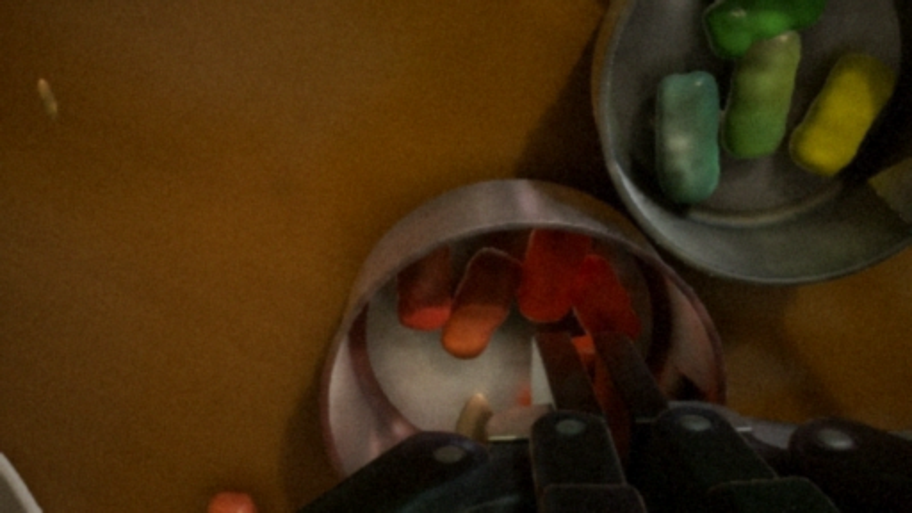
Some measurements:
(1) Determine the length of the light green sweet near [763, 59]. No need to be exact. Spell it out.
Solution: two centimetres
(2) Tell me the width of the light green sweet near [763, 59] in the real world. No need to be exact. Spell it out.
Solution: one centimetre
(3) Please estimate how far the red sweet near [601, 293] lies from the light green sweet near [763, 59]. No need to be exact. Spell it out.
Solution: five centimetres
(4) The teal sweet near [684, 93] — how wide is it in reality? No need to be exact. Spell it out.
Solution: one centimetre
